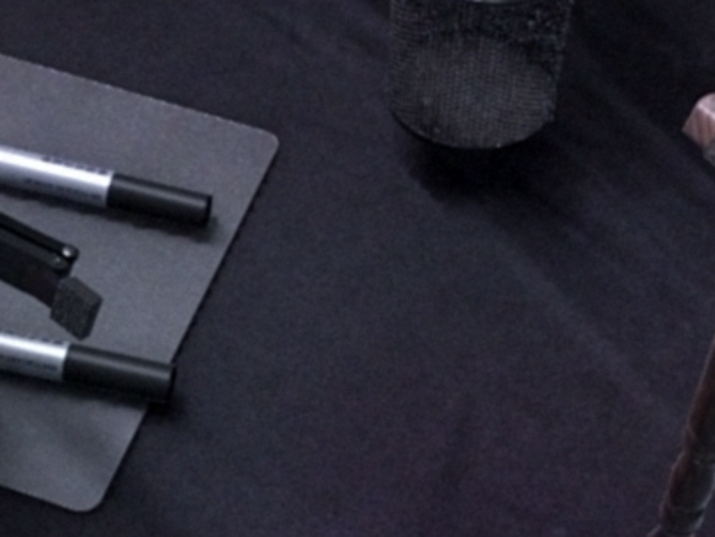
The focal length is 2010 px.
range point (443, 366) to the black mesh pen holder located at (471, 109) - 4.6 in
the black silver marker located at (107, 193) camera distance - 36.2 in
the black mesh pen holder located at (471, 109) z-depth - 35.7 in
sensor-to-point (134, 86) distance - 39.0 in
